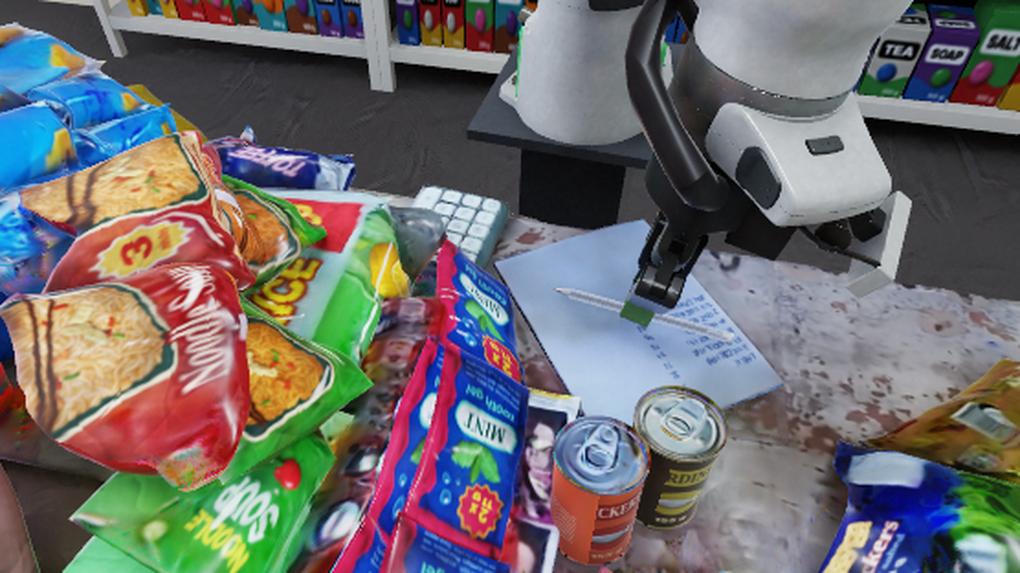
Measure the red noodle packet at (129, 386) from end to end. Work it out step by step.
Real span ≈ 10.8 cm
Opposite edges: (25, 406), (247, 364)
Span in the image = sqrt((247 - 25)^2 + (406 - 364)^2) = 226 px
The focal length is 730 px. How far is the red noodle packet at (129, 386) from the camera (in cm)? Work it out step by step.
Distance = focal length * real span / span in the image = 730 * 10.8 / 226 = 34.9 cm
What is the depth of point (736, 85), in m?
0.366
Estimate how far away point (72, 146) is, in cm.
51.3
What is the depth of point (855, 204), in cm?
36.5
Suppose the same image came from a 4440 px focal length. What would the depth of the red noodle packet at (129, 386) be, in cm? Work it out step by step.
Distance = focal length * real span / span in the image = 4440 * 10.8 / 226 = 212.2 cm
